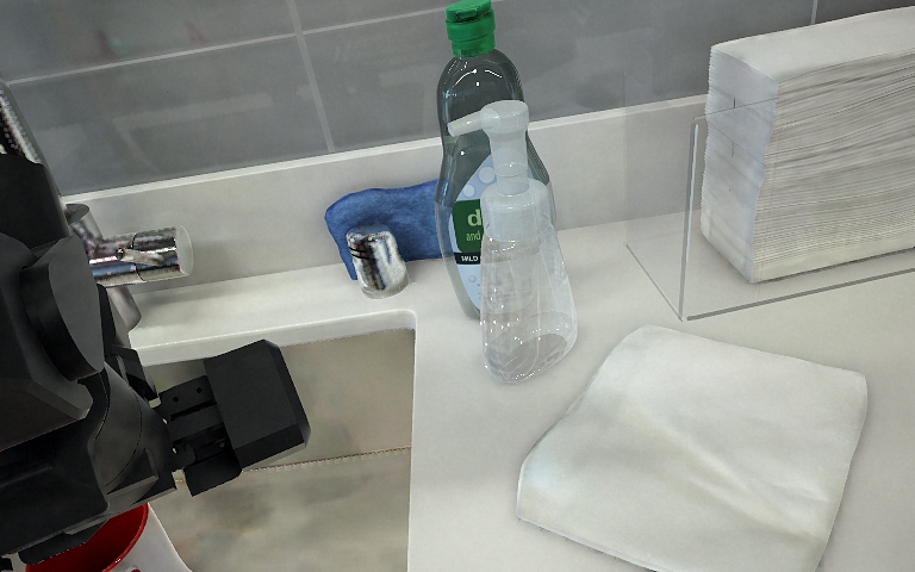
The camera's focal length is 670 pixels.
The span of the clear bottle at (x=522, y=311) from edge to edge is 6.5 cm.
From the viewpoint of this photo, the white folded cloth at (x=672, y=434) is 39.8 cm away.
